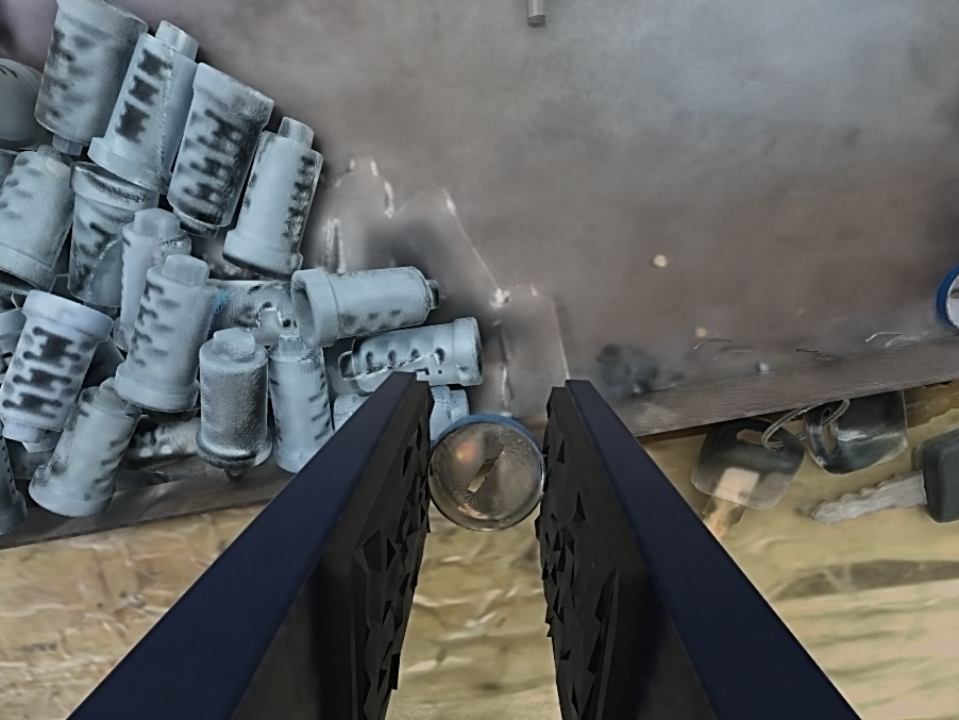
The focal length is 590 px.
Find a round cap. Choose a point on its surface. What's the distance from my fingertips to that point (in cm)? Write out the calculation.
Where the fingertips would meet: pixel (486, 461), depth ≈ 9.1 cm
Round cap: pixel (460, 453), depth ≈ 8.9 cm
Ahead = object depth − fingertip depth = 8.9 − 9.1 = -0.2 cm
Right of the fingertips ≈ -0.4 cm
Down from the fingertips ≈ -0.1 cm
Distance = √(ahead² + right² + down²) = √((-0.2)² + (-0.4)² + (-0.1)²) = 0.5 cm
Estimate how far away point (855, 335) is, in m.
0.149
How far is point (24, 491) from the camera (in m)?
0.174
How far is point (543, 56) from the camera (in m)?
0.132
